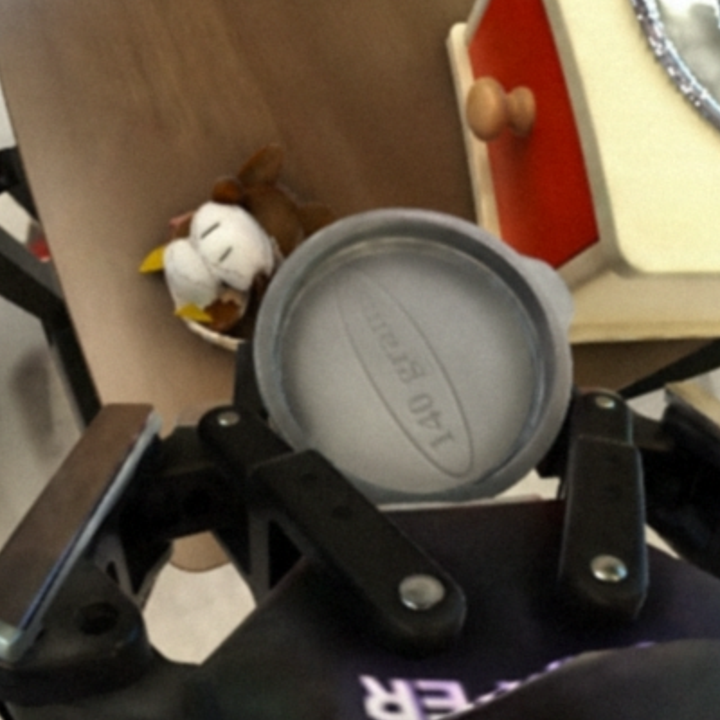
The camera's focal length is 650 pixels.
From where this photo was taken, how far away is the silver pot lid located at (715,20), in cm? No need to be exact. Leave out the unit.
16

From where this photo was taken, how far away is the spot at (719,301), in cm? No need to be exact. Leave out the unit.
22

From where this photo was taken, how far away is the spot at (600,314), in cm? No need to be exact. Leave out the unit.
23

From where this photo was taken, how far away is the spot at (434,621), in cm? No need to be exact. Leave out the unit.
7

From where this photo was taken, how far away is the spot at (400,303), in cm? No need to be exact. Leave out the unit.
14

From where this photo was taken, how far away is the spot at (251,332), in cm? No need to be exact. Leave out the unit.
25

